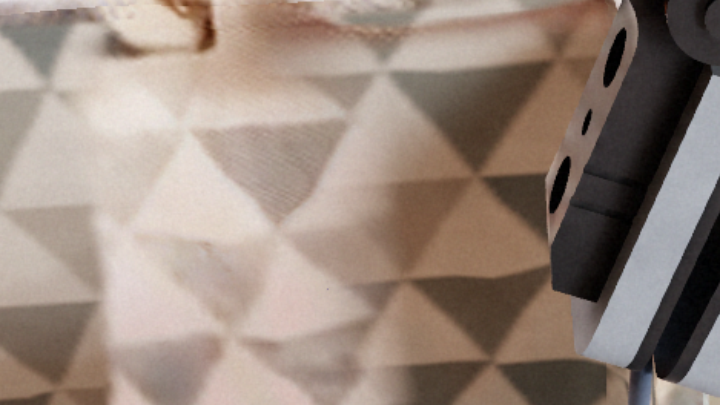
Which is the closer of the two, pixel (148, 32) or pixel (685, 283)? Reply in plain English.
Closer: pixel (685, 283)

What distance separates pixel (118, 359) from the camera in centimetres? Roughly is fine. Reply in plain English.
Roughly 85 cm.

Depth to pixel (267, 194), please. (Unit: centimetres) Roughly is fine. Reply in plain English.
It's 79 cm away.

Say the depth of pixel (363, 198). (Unit: centimetres) Roughly is fine. Reply in plain English.
Estimated at 79 cm.

how far away is pixel (479, 214) from the camera in this shot
(Unit: centimetres) Roughly is fine. Reply in plain English.
Pixel (479, 214) sits about 80 cm away.

What's the distance from my viewpoint to pixel (429, 201) in centimetres? Roughly is fine. Reply in plain English.
It's about 79 cm away.

Please compute the straight-line distance between pixel (429, 201) and pixel (148, 32). (Unit: centimetres) Roughly is fine. Reply in plain English.
approx 11 cm

